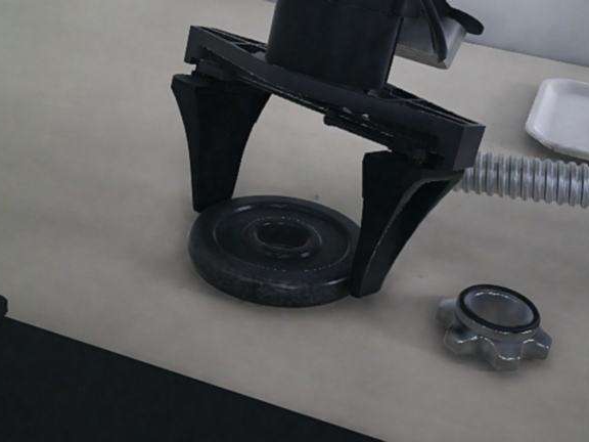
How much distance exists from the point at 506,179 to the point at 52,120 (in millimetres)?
297

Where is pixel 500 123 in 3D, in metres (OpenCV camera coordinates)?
(0.169, -0.080, 0.634)

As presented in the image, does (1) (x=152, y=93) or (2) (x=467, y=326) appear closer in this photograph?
(2) (x=467, y=326)

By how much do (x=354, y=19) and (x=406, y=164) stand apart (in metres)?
0.067

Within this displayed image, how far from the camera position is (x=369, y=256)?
35.0 cm

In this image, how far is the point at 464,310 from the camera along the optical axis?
34.5 centimetres

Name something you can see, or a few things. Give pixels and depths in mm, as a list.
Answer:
- silver star nut [502, 340]: 337 mm
- black plate [247, 225]: 397 mm

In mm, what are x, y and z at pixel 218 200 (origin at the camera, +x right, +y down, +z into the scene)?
(-41, -11, 425)

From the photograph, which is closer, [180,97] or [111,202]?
[180,97]

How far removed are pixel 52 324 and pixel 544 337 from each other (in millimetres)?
213

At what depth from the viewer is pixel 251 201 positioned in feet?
1.382

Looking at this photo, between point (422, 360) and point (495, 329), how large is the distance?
3.4 centimetres

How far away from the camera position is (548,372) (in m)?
0.341

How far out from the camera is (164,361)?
318 mm

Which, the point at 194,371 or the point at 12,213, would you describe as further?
the point at 12,213

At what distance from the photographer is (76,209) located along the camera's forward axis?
0.422 meters

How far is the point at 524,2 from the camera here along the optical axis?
32.77 inches

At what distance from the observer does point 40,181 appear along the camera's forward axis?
445 mm
